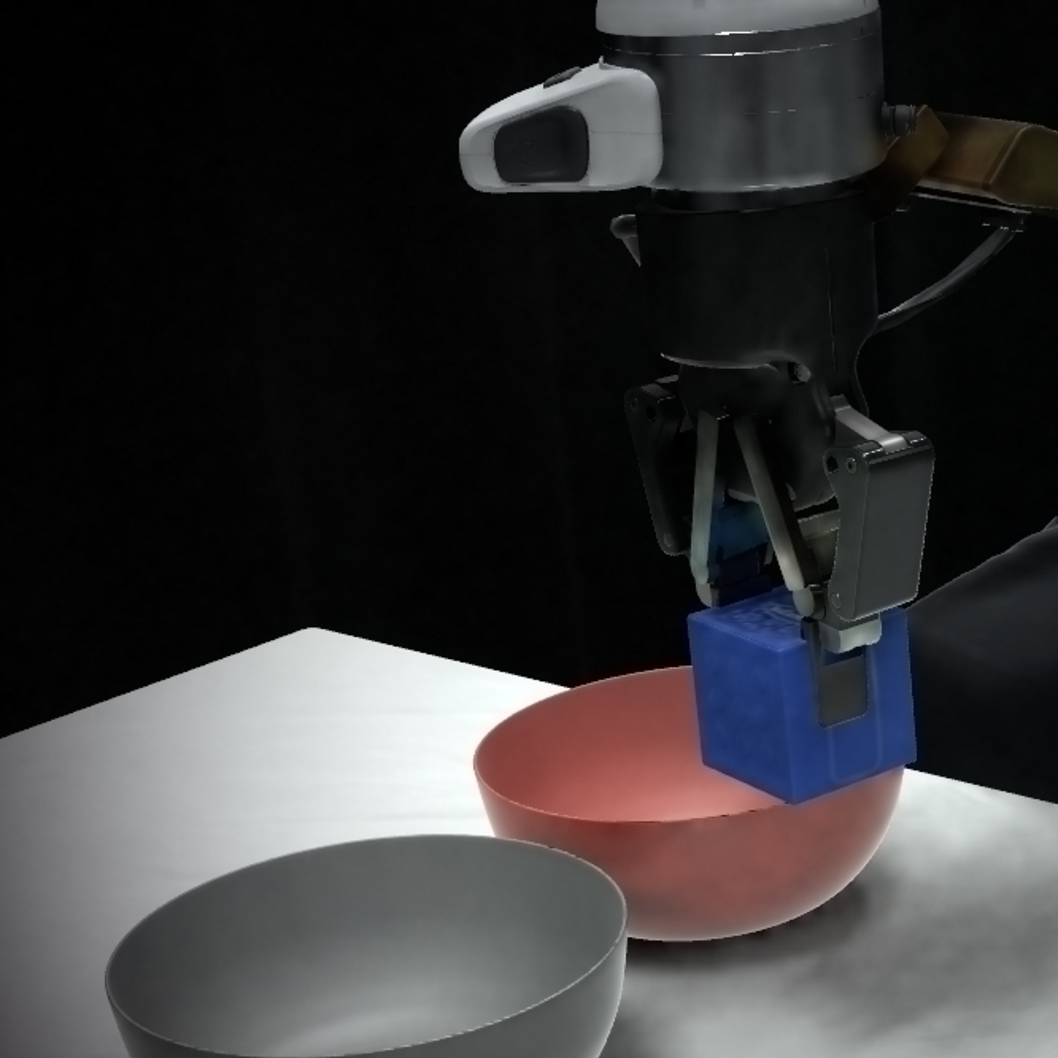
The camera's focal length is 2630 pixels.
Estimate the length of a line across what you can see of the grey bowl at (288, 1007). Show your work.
True size ~ 15.7 cm
Edges: (127, 1053), (623, 970)
Apparent size = sqrt((623 - 127)**2 + (1053 - 970)**2) = 503 px
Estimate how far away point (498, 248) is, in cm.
172.9
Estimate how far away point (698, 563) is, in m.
0.90
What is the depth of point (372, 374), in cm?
169.3
